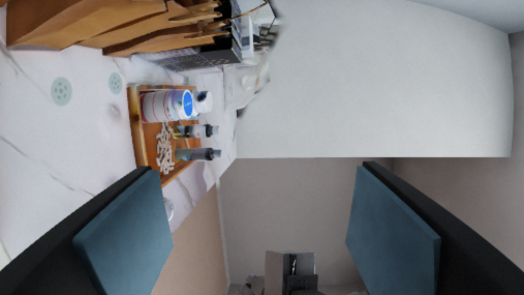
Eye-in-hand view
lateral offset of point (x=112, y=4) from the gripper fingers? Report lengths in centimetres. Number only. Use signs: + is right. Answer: -12.1
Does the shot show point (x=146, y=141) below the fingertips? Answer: no
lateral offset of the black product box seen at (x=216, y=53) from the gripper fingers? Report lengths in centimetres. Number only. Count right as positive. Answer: -7.7
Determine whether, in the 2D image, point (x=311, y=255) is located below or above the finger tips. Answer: below
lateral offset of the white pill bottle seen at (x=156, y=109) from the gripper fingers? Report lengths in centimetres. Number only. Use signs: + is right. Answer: -16.3
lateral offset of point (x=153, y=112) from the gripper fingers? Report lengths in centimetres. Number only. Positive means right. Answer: -17.0
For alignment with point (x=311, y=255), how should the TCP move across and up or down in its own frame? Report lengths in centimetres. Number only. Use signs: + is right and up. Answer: (6.8, -16.1)
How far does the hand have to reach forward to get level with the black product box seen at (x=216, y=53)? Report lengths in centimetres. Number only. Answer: 37.5
